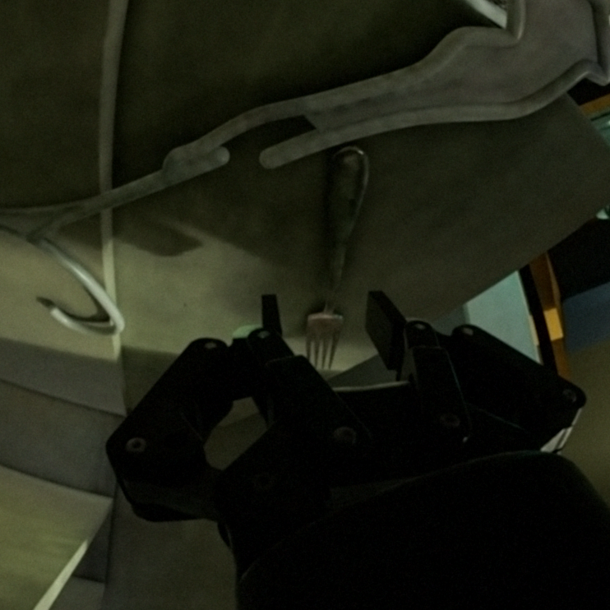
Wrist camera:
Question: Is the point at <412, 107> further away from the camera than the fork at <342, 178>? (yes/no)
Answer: No

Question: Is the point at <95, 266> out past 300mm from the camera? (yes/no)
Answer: No

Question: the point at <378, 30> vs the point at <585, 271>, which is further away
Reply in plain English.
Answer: The point at <585, 271>, by depth.

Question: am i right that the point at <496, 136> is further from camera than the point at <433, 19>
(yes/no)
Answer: Yes

